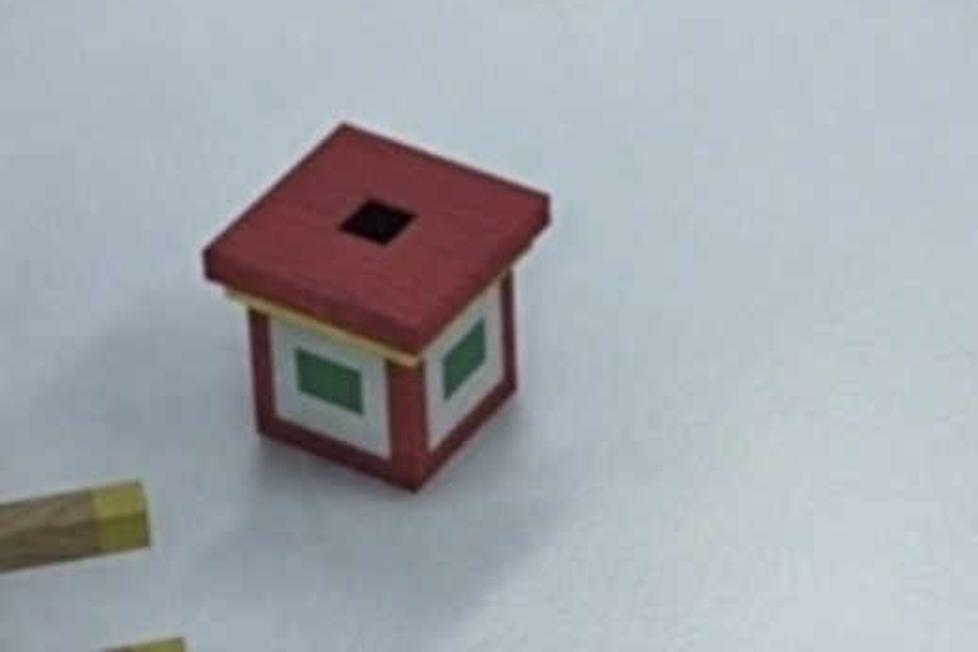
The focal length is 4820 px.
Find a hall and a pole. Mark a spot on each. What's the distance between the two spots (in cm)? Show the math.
Hall: at (377, 279), depth ≈ 130.6 cm
Pole: at (104, 534), depth ≈ 122.3 cm
Offset across the image ≈ 8.8 cm
Depth offset = 130.6 - 122.3 = 8.3 cm
Distance = sqrt(offset across the image^2 + depth offset^2) = sqrt(8.8^2 + 8.3^2) = 12.1 cm
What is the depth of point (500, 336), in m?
1.355
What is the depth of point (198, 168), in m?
1.463
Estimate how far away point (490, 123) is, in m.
1.482
